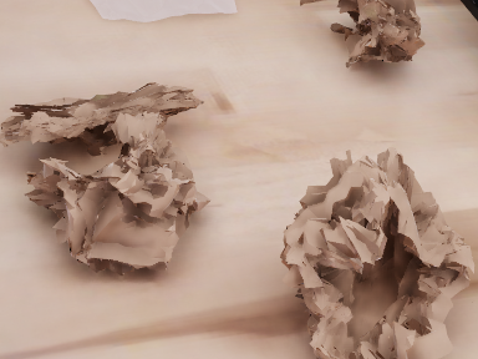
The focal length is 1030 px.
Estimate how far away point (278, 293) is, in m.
0.415
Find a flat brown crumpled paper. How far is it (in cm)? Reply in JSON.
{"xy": [49, 124], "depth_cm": 42.8}
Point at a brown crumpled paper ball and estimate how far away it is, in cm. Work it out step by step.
Location: (377, 306)
Edges: (307, 320), (445, 221)
Span in the image = √((445 − 307)² + (320 − 221)²) = 170 px
Real span ≈ 6.8 cm
Depth = focal length × real span / span in the image = 1030 × 6.8 / 170 = 41.2 cm
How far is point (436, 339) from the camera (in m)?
0.381
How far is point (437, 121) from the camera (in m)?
0.527
